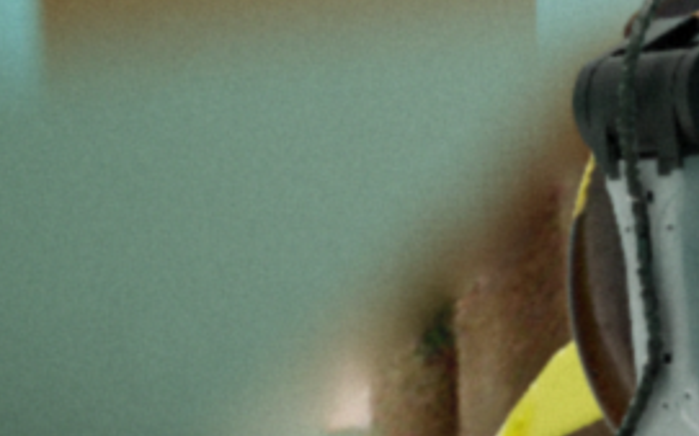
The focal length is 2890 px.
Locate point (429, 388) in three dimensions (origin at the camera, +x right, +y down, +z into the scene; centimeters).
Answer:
(9.3, 19.8, 336.1)

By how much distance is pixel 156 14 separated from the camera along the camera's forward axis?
3.628 meters

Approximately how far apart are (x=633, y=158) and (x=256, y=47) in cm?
176.9

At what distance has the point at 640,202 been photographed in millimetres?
1797

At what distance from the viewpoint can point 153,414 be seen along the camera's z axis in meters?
3.637

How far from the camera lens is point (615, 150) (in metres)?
1.818

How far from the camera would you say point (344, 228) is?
11.284ft

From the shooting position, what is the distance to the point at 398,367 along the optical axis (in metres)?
3.390

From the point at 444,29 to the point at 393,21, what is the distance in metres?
0.077

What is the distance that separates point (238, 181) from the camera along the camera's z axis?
3544mm

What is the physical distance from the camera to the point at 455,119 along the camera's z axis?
333.4 centimetres

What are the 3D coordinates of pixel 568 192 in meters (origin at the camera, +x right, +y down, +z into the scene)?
(0.245, -0.029, 3.234)

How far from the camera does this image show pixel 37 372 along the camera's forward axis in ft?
12.354

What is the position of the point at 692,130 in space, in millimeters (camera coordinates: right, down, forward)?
(211, -54, 1777)
